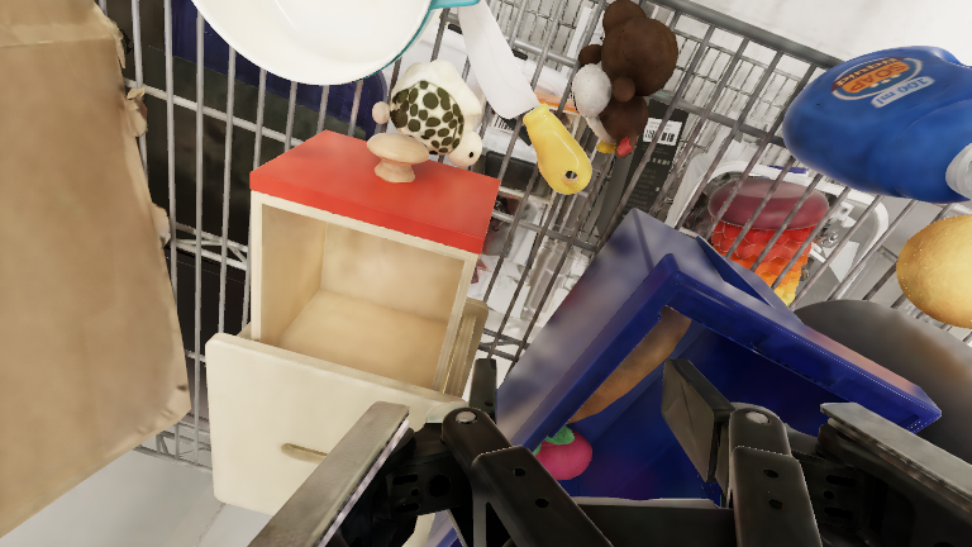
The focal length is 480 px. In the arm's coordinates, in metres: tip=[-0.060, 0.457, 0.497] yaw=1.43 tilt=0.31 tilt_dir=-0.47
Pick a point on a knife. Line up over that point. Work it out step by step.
Knife: at (560, 153)
Where the gripper would land: (558, 100)
Error right in the image ≈ -0.005 m
Error up in the image ≈ 0.039 m (measured parallel to the ground, though from here the point appears below the landing spot)
Image right, in the arm's axes = (cos(yaw), sin(yaw)) = (cos(1.43), sin(1.43)) = (0.140, 0.990)
Image up, in the arm's axes = (-sin(yaw), cos(yaw)) = (-0.990, 0.140)
Move = error right · image right + error up · image up = -0.005 · (0.140, 0.990) + 0.039 · (-0.990, 0.140) = (-0.039, 0.001) m
Target = tip + move = (-0.060, 0.457) + (-0.039, 0.001) = (-0.099, 0.458) m
Length of the move = √((-0.039)² + 0.001²) = 0.039 m
Already lined up (within 0.02 m)? 0.039 ≥ 0.02, so no
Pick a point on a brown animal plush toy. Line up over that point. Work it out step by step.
Brown animal plush toy: at (642, 60)
Where the gripper would land: (558, 100)
Error right in the image ≈ 0.029 m
Error up in the image ≈ 0.092 m
Image right, in the arm's axes = (cos(yaw), sin(yaw)) = (cos(1.43), sin(1.43)) = (0.140, 0.990)
Image up, in the arm's axes = (-sin(yaw), cos(yaw)) = (-0.990, 0.140)
Move = error right · image right + error up · image up = 0.029 · (0.140, 0.990) + 0.092 · (-0.990, 0.140) = (-0.087, 0.042) m
Target = tip + move = (-0.060, 0.457) + (-0.087, 0.042) = (-0.147, 0.499) m
Length of the move = √((-0.087)² + 0.042²) = 0.097 m
Already lined up (within 0.02 m)? 0.097 ≥ 0.02, so no
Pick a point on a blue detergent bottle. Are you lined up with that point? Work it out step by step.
Blue detergent bottle: at (852, 108)
Where the gripper would land: (558, 100)
Error right in the image ≈ 0.122 m
Error up in the image ≈ 0.072 m
Image right, in the arm's axes = (cos(yaw), sin(yaw)) = (cos(1.43), sin(1.43)) = (0.140, 0.990)
Image up, in the arm's axes = (-sin(yaw), cos(yaw)) = (-0.990, 0.140)
Move = error right · image right + error up · image up = 0.122 · (0.140, 0.990) + 0.072 · (-0.990, 0.140) = (-0.054, 0.131) m
Target = tip + move = (-0.060, 0.457) + (-0.054, 0.131) = (-0.114, 0.588) m
Length of the move = √((-0.054)² + 0.131²) = 0.142 m
Lined up (within 0.02 m)? 0.142 ≥ 0.02, so no
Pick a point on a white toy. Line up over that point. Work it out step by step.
White toy: at (427, 99)
Where the gripper would land: (558, 100)
Error right in the image ≈ -0.080 m
Error up in the image ≈ 0.072 m
Image right, in the arm's axes = (cos(yaw), sin(yaw)) = (cos(1.43), sin(1.43)) = (0.140, 0.990)
Image up, in the arm's axes = (-sin(yaw), cos(yaw)) = (-0.990, 0.140)
Move = error right · image right + error up · image up = -0.080 · (0.140, 0.990) + 0.072 · (-0.990, 0.140) = (-0.082, -0.069) m
Target = tip + move = (-0.060, 0.457) + (-0.082, -0.069) = (-0.142, 0.388) m
Length of the move = √((-0.082)² + (-0.069)²) = 0.107 m
Already lined up (within 0.02 m)? 0.107 ≥ 0.02, so no
